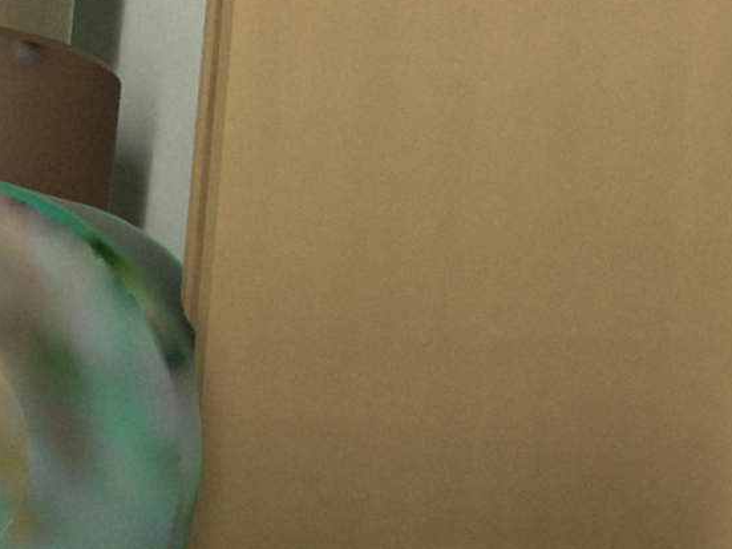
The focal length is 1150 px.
Q: What's the depth of the surface at (577, 306) in this frame? Use cm.
A: Approx. 9.3 centimeters.
Q: Give me the depth of the surface at (298, 372). Use cm.
A: Approx. 9.6 centimeters.
Q: distance from camera to the surface at (250, 136)? Use cm.
A: Approx. 9.9 centimeters.
Q: Quick check: how far is the surface at (395, 229) from the surface at (354, 216)? Use cm.
A: Approx. 0.4 centimeters.
Q: How far off is the surface at (395, 73) from whoever took this picture? Use cm.
A: Approx. 9.7 centimeters.
Q: how far the surface at (295, 360) from the surface at (577, 306)
Use cm.
A: Approx. 2.4 centimeters.
Q: How far is the surface at (395, 229) from where the picture was taken? Use cm.
A: Approx. 9.6 centimeters.
Q: Need depth of the surface at (295, 360) from the camera. Use cm.
A: Approx. 9.6 centimeters.
